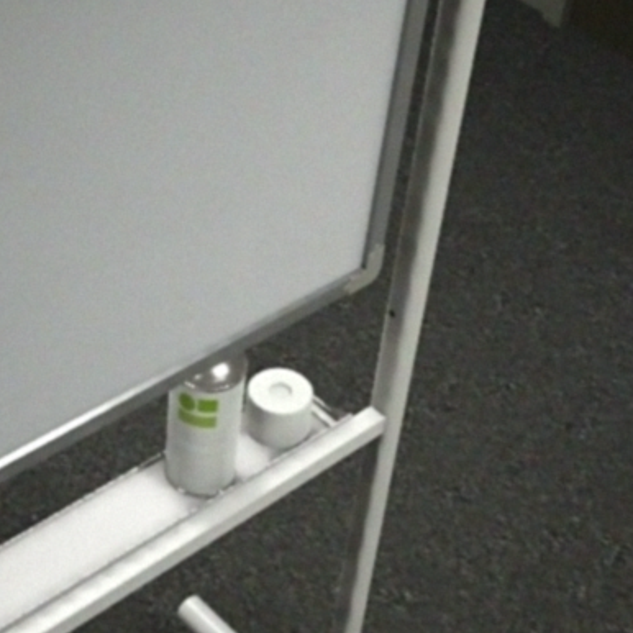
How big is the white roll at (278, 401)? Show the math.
Real size ≈ 7.4 cm
Endpoints: (278, 369), (278, 447)
Size in the image = 447 - 369 = 78 px
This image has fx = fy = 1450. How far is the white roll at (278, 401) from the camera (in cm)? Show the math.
Depth = focal length · real size / size in the image = 1450 · 7.4 / 78 = 137.6 cm
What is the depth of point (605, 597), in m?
2.144
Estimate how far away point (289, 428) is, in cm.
133.6
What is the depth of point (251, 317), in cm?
113.8
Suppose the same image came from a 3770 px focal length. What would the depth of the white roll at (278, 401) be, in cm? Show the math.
Depth = focal length · real size / size in the image = 3770 · 7.4 / 78 = 357.7 cm
